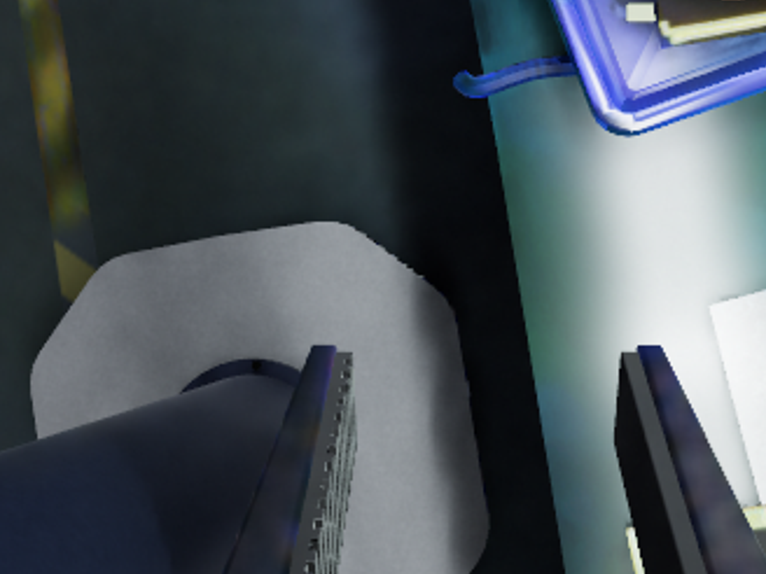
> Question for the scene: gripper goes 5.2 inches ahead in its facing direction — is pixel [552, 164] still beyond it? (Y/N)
Y
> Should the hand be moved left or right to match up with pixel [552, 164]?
Confirmed: right.
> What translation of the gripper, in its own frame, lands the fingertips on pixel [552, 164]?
Move the gripper 1.2 inches to the right, 1.4 inches down and 8.2 inches forward.
